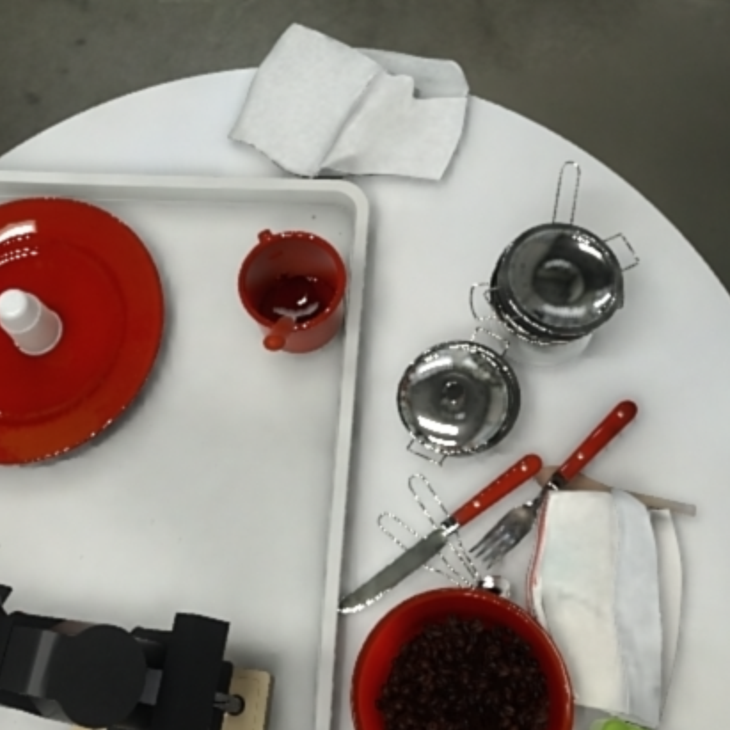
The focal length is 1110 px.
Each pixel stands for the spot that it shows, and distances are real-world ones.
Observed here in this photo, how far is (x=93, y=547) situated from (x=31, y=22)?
1.406 metres

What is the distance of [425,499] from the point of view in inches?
37.26

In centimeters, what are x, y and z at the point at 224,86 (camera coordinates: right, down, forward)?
(-14.0, -27.9, 109.4)

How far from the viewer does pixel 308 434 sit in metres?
0.966

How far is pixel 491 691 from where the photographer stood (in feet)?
2.873

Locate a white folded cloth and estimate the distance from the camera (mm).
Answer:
(293,96), 1053 mm

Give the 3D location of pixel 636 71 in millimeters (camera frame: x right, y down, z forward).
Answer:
(469, -506, 1912)

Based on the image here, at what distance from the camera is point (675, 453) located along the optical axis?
0.947m

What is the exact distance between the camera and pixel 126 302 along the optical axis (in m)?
1.001

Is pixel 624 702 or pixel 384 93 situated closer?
pixel 624 702

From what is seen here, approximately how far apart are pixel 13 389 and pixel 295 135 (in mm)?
351

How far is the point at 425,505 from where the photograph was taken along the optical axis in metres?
0.945

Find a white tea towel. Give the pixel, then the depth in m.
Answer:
(601, 583), 0.892 m

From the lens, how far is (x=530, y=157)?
41.19 inches

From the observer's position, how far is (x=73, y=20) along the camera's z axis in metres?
2.025

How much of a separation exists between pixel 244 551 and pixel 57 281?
311 mm

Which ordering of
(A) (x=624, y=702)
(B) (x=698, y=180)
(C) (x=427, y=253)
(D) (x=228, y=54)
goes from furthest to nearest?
(D) (x=228, y=54), (B) (x=698, y=180), (C) (x=427, y=253), (A) (x=624, y=702)

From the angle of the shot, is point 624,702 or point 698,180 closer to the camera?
point 624,702

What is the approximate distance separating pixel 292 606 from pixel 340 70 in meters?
0.503
